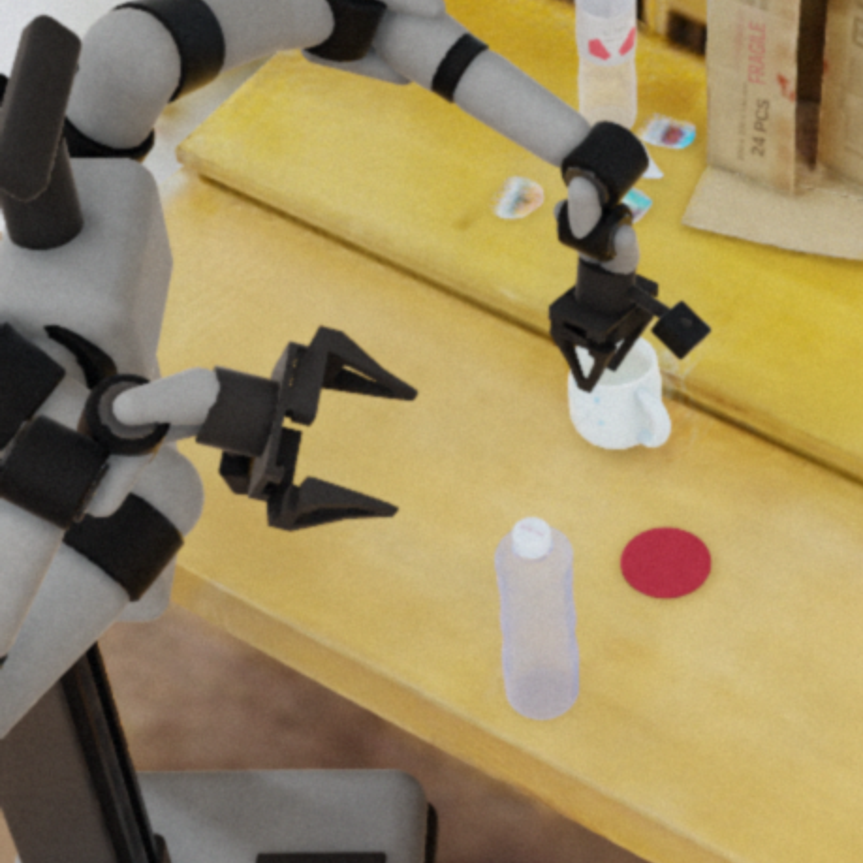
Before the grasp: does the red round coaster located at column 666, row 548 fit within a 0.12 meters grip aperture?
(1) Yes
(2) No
1
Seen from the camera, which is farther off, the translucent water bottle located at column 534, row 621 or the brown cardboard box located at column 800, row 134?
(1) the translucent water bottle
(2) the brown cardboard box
2
